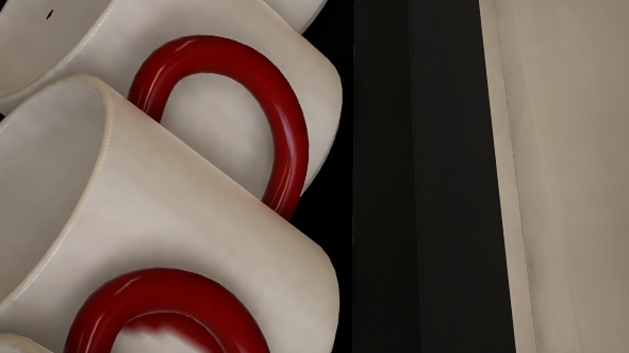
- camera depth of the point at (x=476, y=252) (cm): 36
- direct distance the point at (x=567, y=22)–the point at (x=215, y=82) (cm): 108
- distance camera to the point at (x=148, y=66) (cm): 31
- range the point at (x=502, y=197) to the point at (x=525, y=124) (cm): 13
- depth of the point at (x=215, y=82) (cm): 35
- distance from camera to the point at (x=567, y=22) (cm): 136
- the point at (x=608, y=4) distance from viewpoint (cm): 133
